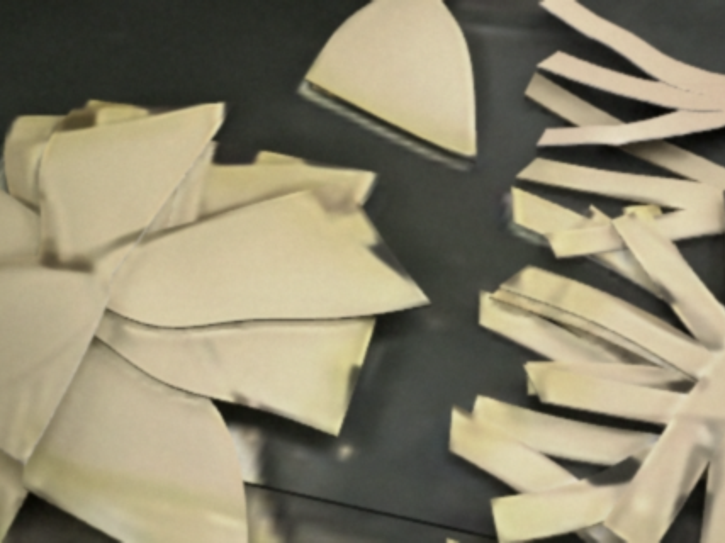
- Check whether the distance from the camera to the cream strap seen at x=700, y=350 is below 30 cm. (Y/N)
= N
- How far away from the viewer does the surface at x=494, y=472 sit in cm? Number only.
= 49.6
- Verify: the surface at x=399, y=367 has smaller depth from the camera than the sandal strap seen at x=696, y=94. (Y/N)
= Y
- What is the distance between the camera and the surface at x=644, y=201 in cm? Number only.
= 58.7
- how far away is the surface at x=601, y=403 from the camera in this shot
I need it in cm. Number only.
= 51.3
